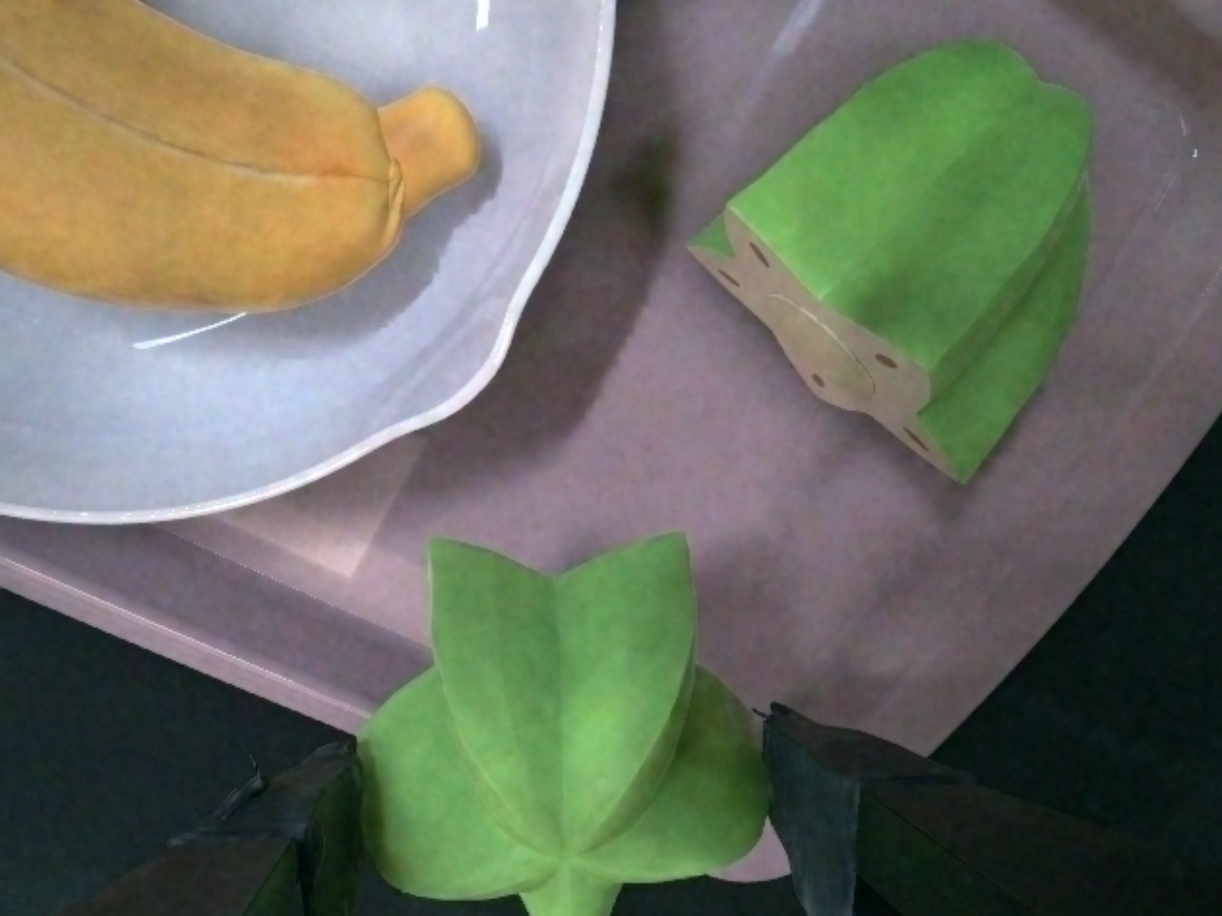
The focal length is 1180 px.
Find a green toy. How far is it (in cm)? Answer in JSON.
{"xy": [585, 738], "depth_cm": 11.8}
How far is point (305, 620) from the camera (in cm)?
17.9
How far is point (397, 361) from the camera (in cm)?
14.8
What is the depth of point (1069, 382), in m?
0.171
